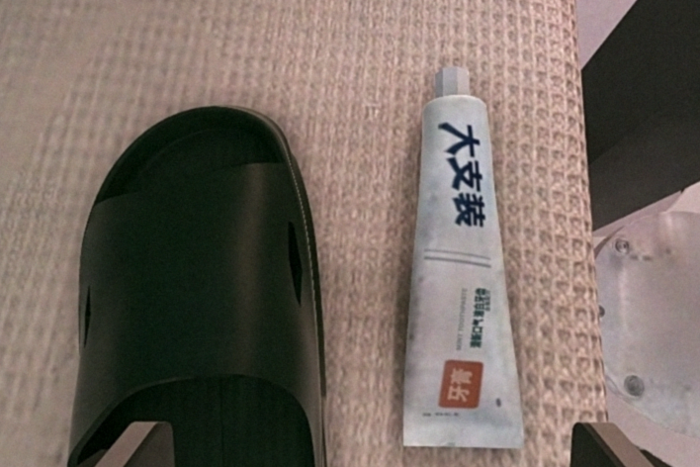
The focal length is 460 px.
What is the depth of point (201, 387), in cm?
20.6
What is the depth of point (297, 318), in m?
0.179
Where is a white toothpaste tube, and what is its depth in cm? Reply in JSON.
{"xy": [440, 362], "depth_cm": 20.4}
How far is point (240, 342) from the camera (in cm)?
15.4
